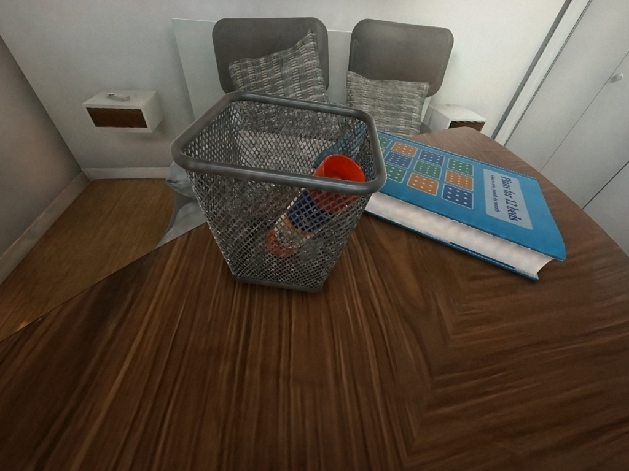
<question>Estimate the camera's range to the spot at pixel <308, 313>. Answer in meters. Tell me briefly.</question>
<answer>0.183 metres.</answer>
<question>Please tell me the depth of the grey mesh bin at <275, 267> as seen from the camera. Answer in meters. Tell me briefly.</question>
<answer>Estimated at 0.170 metres.</answer>
<question>Along the viewing direction, how far away is the spot at pixel <438, 433>, in meters? Answer in a sentence.</question>
<answer>I'd estimate 0.142 metres.</answer>
<question>which of the spot at pixel <255, 62> and the spot at pixel <110, 428> does the camera see from farther away
Answer in a sentence.</question>
<answer>The spot at pixel <255, 62> is further.</answer>
